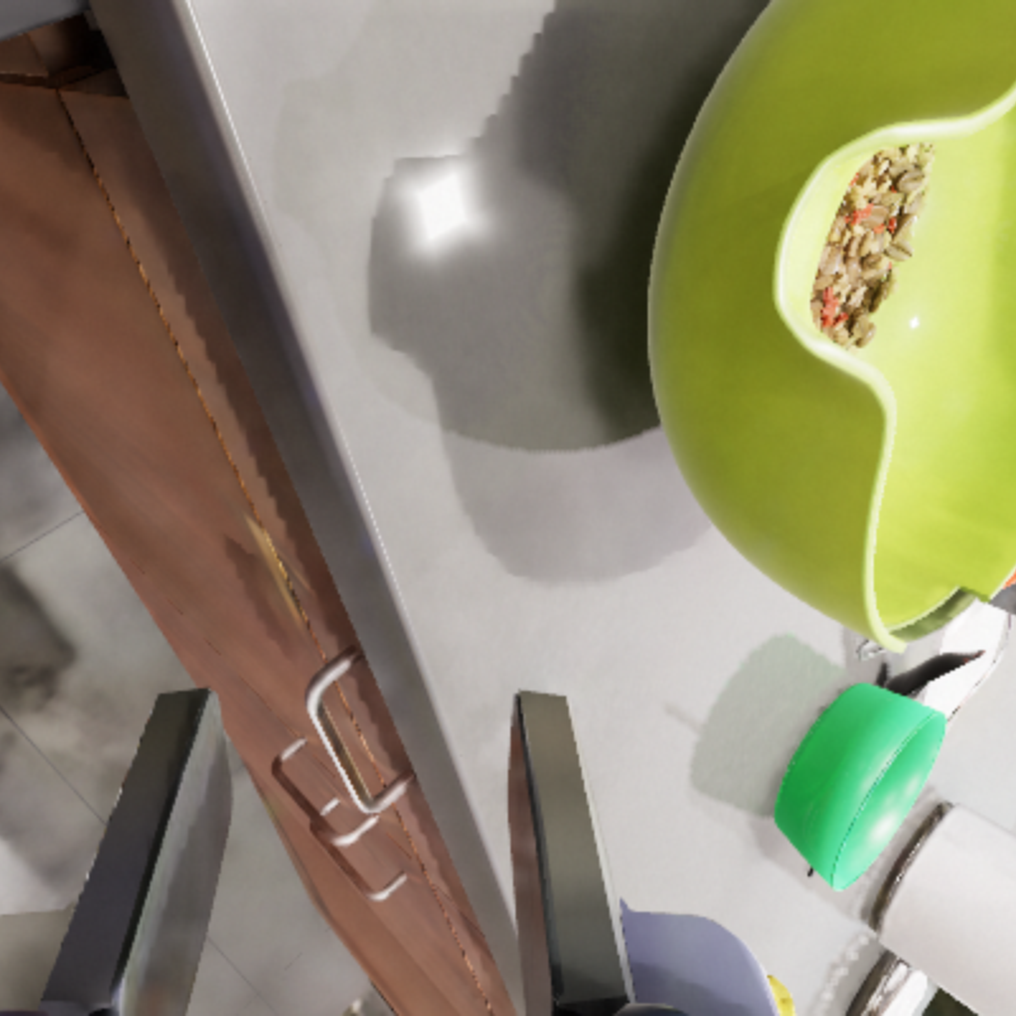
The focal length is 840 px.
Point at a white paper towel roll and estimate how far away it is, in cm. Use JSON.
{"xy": [941, 915], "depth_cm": 80.2}
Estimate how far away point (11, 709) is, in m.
1.178
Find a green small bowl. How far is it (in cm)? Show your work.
Pixel: (829, 796)
Endpoints: (805, 860), (903, 696)
Apparent span = sqrt((903 - 805)^2 + (860 - 696)^2) = 191 px
Real span: about 10.8 cm
Depth = focal length * real span / apparent span = 840 * 10.8 / 191 = 47.5 cm
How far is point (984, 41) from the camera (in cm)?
13.1
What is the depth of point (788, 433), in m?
0.162
